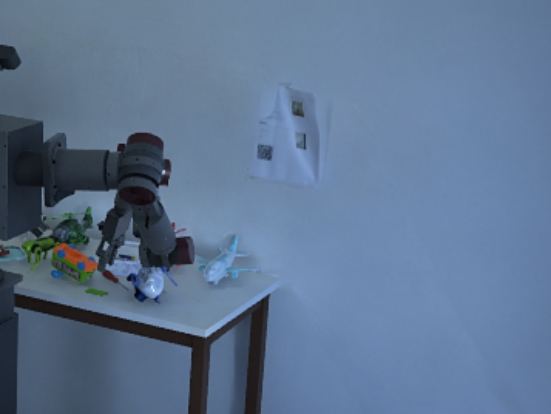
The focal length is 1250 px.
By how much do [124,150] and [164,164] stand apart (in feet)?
0.958

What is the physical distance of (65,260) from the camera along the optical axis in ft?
11.854

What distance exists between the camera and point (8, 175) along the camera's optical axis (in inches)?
119.55

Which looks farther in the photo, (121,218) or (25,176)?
(121,218)

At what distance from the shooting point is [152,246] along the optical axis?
317.6 centimetres

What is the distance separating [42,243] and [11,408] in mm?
575

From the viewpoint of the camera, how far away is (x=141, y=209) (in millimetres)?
3077

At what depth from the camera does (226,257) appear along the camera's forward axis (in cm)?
373.2

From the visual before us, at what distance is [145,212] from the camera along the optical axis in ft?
10.205

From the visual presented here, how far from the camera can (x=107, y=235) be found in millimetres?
3462

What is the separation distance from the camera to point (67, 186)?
3050 millimetres

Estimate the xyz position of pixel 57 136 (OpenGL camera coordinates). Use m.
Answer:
(-0.537, 0.173, -3.074)

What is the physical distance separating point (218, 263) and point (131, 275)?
27.5 centimetres

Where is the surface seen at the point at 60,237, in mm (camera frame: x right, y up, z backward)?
(-663, -93, -3848)

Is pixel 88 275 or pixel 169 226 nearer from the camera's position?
pixel 169 226

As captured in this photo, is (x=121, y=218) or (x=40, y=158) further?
(x=121, y=218)

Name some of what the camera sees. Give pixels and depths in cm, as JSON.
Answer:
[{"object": "light blue toy airplane", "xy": [223, 266], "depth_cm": 367.6}, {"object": "green toy helicopter", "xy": [70, 230], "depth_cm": 386.6}, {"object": "lime green robot dog", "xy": [40, 246], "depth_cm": 371.7}]

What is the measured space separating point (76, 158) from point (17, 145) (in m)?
0.151
